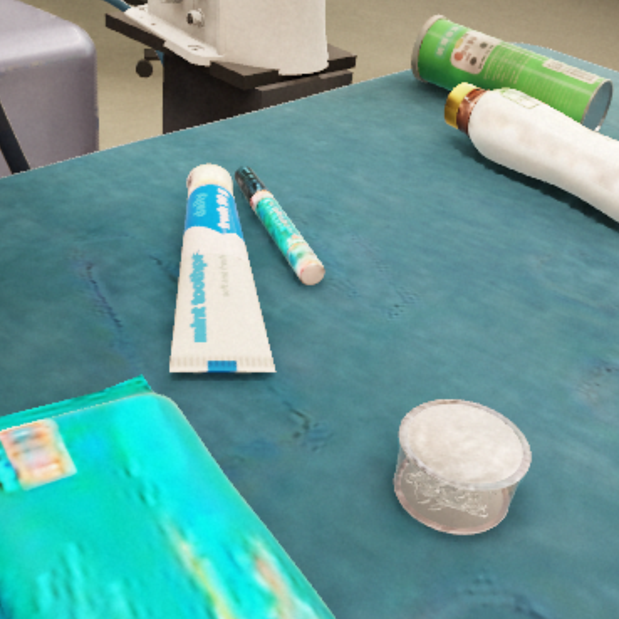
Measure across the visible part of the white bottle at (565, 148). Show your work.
True span ≈ 5.4 cm
Endpoints: (549, 182), (578, 123)
Span in the image = sqrt((578 - 549)^2 + (182 - 123)^2) = 66 px
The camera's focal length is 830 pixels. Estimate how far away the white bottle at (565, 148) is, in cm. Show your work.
Distance from the camera = focal length * true span / span in the image = 830 * 5.4 / 66 = 67.9 cm
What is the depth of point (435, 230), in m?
0.618
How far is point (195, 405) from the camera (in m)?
0.409
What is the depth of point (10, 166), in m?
0.595
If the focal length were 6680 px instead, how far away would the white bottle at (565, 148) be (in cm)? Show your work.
Distance from the camera = focal length * true span / span in the image = 6680 * 5.4 / 66 = 546.5 cm
